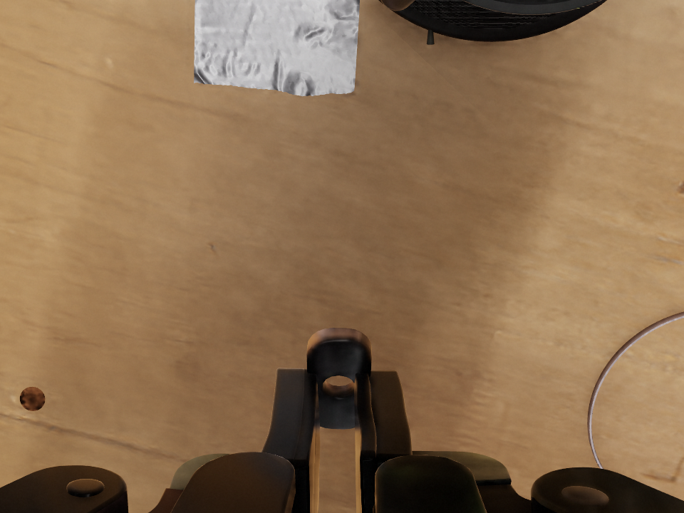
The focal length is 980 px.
Q: Say the depth of point (3, 57).
A: ~29.3 cm
Q: How far is point (95, 348) from where the picture was taken?
A: ~32.6 cm
Q: Determine the distance from point (481, 205) to point (504, 252).
A: ~1.8 cm
